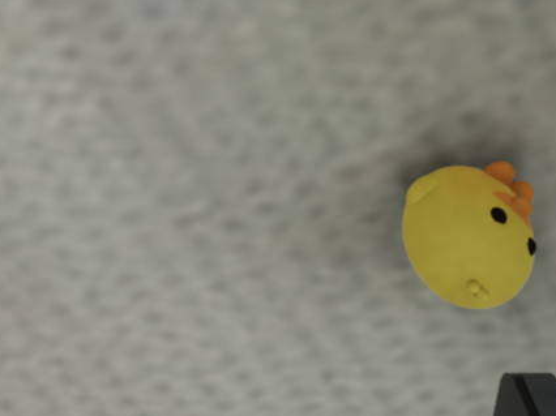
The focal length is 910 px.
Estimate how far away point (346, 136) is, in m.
0.236
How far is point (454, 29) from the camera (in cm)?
22.2
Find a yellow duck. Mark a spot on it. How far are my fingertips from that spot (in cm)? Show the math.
Where the fingertips would meet: pixel (226, 386), depth ≈ 15.1 cm
Yellow duck: pixel (461, 214), depth ≈ 21.2 cm
Ahead = object depth - fingertip depth = 21.2 - 15.1 = 6.1 cm
Right of the fingertips ≈ 5.6 cm
Down from the fingertips ≈ -2.2 cm
Straight-line distance = sqrt(ahead^2 + right^2 + down^2) = sqrt(6.1^2 + 5.6^2 + (-2.2)^2) = 8.6 cm
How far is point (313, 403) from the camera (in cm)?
27.8
